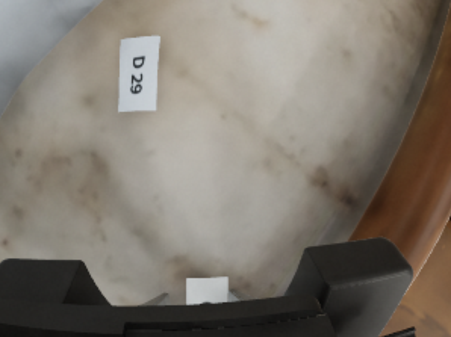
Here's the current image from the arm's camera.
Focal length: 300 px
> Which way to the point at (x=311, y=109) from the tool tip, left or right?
right
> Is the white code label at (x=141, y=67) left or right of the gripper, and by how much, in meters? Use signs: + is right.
-0.027
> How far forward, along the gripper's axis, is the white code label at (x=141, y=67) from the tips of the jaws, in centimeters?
3.9
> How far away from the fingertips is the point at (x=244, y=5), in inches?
6.1
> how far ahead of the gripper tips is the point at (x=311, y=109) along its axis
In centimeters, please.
3.5
